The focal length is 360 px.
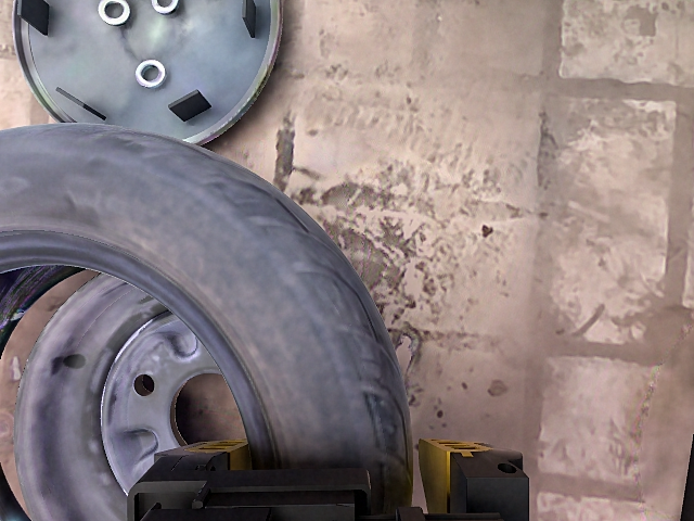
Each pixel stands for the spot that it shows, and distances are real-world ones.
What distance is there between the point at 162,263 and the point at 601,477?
0.33m

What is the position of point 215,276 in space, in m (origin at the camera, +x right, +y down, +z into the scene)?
(-0.053, 0.006, 0.143)

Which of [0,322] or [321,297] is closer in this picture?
[321,297]

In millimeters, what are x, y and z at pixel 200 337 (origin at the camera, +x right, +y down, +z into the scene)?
(-63, 33, 155)

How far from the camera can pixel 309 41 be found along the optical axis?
0.28m

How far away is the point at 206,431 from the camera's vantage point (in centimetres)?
27.6

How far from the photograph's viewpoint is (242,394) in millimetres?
152

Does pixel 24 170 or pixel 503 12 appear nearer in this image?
pixel 24 170

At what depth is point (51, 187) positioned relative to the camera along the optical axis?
0.15 meters

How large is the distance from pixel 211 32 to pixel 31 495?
333 millimetres

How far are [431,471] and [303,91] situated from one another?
266 mm

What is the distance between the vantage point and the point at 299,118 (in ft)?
0.92

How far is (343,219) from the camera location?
277 millimetres

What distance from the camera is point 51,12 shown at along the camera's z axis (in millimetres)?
278

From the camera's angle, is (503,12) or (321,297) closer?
(321,297)

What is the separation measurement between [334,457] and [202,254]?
95 millimetres

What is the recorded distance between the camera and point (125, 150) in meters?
0.15
